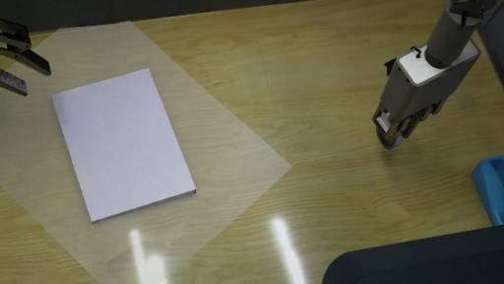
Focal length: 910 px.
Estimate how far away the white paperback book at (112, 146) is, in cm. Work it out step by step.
Real size: about 14.4 cm
Edge pixels: (72, 160), (172, 128)
Apparent size = sqrt((172 - 72)^2 + (160 - 128)^2) = 105 px
Distance from the camera = focal length * real size / apparent size = 910 * 14.4 / 105 = 124.8 cm
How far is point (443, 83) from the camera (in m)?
1.062
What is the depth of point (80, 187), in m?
1.221
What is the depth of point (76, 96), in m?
1.288
